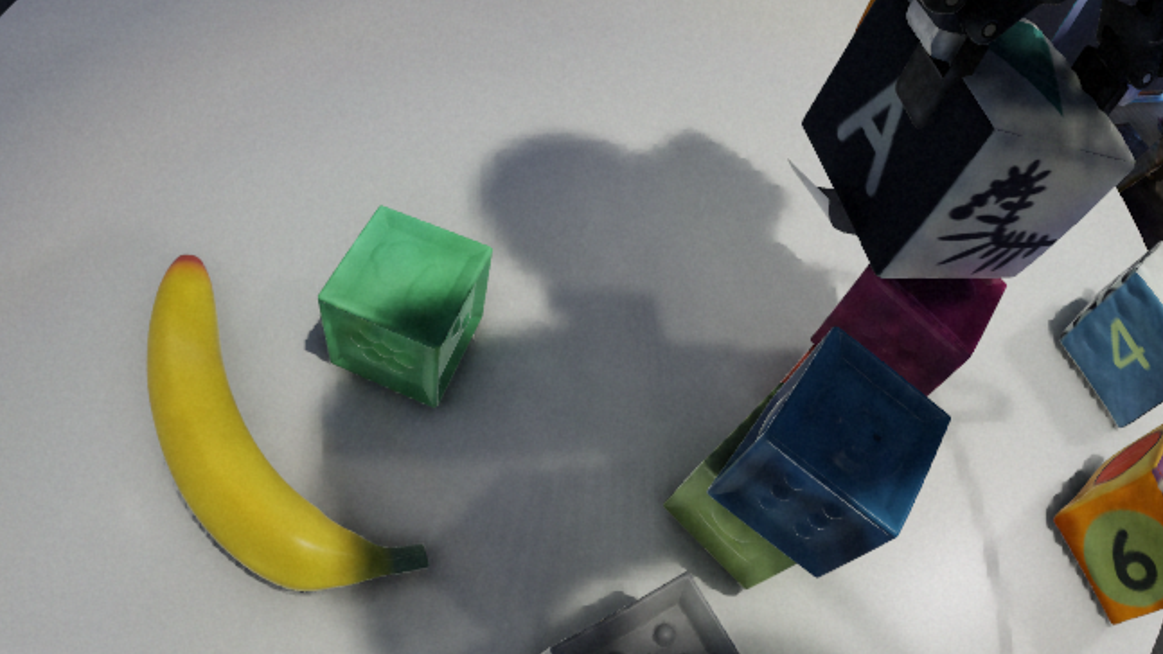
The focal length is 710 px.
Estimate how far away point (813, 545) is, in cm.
22.4
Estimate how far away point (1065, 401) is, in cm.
35.8
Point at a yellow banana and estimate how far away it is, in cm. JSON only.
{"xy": [337, 556], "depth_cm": 23.8}
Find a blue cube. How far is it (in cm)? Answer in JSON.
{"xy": [856, 498], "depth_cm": 19.2}
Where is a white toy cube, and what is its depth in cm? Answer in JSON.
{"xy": [1023, 173], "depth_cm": 18.0}
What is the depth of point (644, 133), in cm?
43.1
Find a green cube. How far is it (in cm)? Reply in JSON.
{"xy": [405, 324], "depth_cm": 27.0}
